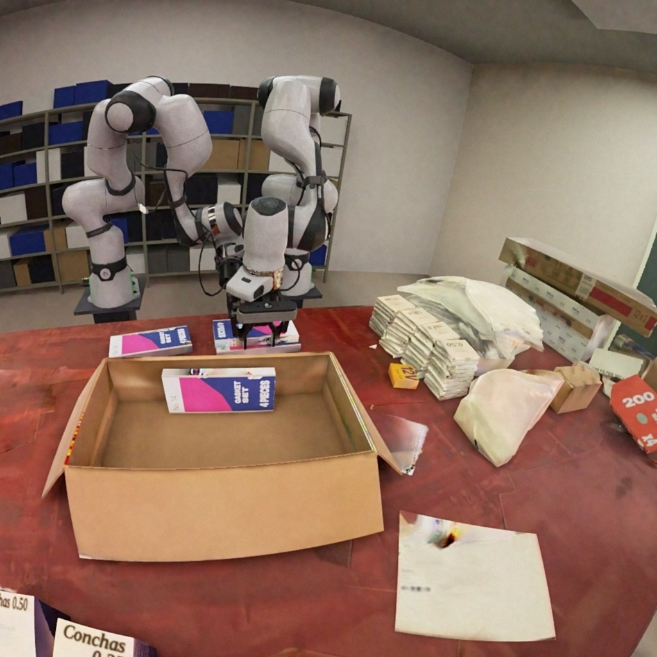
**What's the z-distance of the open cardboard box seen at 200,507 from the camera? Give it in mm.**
384 mm

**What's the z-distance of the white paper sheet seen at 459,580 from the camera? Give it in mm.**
390 mm

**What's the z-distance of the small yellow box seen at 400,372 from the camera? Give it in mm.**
803 mm

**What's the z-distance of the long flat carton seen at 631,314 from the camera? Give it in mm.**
889 mm

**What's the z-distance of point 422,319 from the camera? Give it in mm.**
909 mm

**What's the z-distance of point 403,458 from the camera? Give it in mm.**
609 mm

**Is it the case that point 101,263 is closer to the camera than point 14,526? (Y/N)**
N

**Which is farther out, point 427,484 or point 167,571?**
point 427,484

